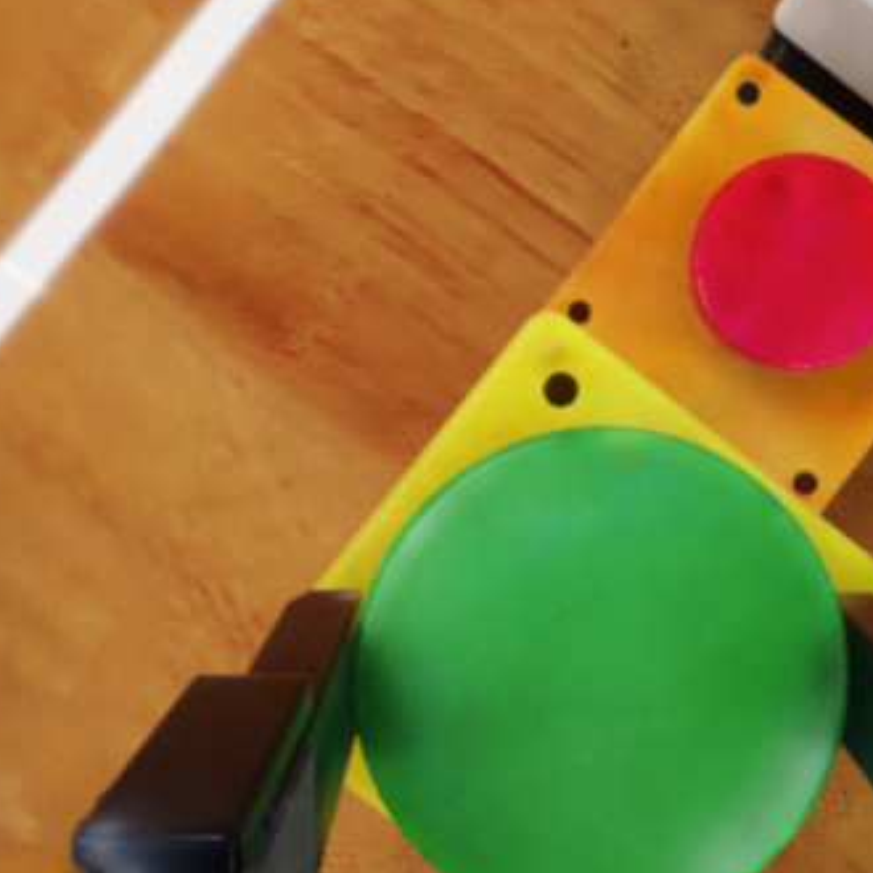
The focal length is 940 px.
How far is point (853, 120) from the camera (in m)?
0.230
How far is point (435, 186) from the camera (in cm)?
25.8
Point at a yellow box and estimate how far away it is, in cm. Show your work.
Position in the image: (683, 718)
Endpoints: (383, 500), (798, 826)
Apparent span = √((798 - 383)² + (826 - 500)²) = 528 px
Physical span ≈ 6.7 cm
Distance from the camera = focal length · physical span / apparent span = 940 · 6.7 / 528 = 11.9 cm
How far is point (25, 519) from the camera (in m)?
0.255
